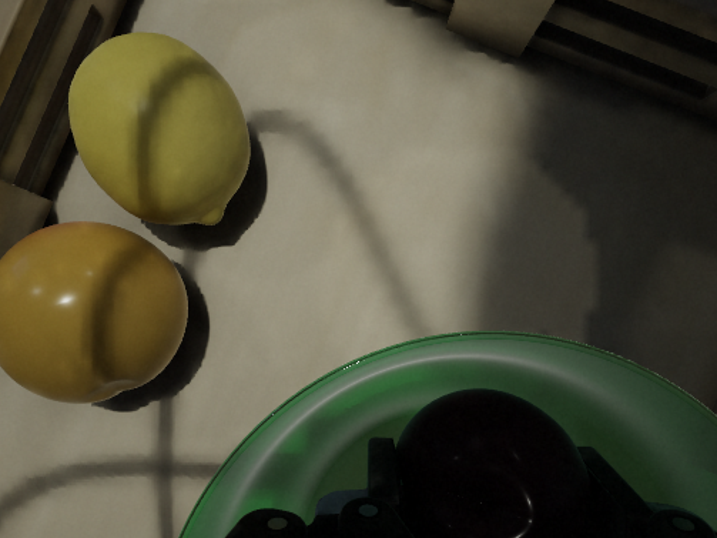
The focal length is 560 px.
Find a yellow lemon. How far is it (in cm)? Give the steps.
Position in the image: (133, 133)
Edge pixels: (116, 202), (200, 54)
Apparent size = √((200 - 116)² + (202 - 54)²) = 170 px
Physical size ≈ 5.3 cm
Distance from the camera = focal length · physical size / apparent size = 560 · 5.3 / 170 = 17.5 cm
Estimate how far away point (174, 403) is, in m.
0.209
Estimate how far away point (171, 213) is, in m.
0.178
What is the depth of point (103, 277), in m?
0.161
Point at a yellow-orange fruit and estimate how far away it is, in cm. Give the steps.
Position in the image: (84, 310)
Edge pixels: (84, 221), (84, 403)
Apparent size = 403 - 221 = 182 px
Physical size ≈ 5.6 cm
Distance from the camera = focal length · physical size / apparent size = 560 · 5.6 / 182 = 17.2 cm
